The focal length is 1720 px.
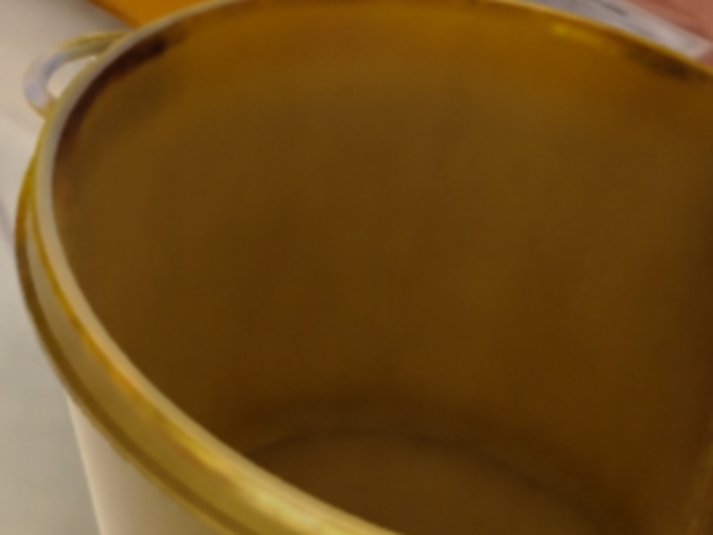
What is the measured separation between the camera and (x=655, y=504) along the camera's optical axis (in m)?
0.312

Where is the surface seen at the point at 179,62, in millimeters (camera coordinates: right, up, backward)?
(-27, 32, -275)

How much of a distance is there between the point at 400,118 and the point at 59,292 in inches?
4.13

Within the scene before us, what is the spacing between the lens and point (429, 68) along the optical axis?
30.4 cm

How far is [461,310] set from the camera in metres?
0.324

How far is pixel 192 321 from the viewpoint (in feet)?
0.983

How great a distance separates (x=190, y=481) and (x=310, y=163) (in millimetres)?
111

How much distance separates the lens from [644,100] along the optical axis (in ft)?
0.991

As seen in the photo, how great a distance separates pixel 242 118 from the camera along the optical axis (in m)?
0.291

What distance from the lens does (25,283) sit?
22.7 cm

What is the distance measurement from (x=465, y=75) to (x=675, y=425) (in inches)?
2.89

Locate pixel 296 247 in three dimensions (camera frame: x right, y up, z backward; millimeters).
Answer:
(-11, 4, -311)

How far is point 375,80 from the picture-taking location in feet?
0.991

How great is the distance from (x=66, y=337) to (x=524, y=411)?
0.133 meters

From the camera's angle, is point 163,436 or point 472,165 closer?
point 163,436

